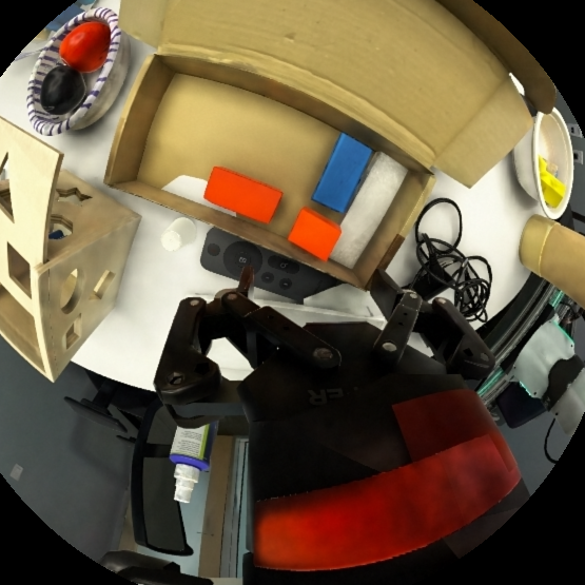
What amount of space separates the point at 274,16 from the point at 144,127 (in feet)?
0.48

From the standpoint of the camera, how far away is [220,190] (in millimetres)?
165

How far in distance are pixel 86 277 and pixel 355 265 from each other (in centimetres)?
25.5

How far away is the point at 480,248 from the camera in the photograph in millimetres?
245

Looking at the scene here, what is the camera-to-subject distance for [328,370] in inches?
2.90

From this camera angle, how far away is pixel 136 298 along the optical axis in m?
0.24

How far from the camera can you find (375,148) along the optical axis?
0.17m

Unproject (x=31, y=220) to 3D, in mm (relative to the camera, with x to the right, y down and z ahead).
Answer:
(-150, -38, 67)

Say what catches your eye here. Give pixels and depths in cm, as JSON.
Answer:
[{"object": "white bottle cap", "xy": [177, 237], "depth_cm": 18.0}, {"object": "long red block", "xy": [262, 200], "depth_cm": 17.3}, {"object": "tan water bottle", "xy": [533, 239], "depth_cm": 21.2}, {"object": "wooden shape sorter cube", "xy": [78, 291], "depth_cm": 13.9}, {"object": "plain blue block", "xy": [348, 163], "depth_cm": 16.0}]

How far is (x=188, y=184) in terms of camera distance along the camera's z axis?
0.19m

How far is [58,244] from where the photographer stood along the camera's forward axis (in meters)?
0.10

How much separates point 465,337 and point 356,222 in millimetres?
146

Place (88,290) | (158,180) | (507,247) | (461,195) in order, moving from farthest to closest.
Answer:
(507,247) → (461,195) → (158,180) → (88,290)

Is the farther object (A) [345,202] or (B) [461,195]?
(B) [461,195]

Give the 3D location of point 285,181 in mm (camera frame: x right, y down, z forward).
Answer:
(-6, -99, 193)

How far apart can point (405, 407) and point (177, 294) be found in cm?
26.0

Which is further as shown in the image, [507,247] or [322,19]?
[507,247]

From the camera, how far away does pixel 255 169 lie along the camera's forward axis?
0.18 meters
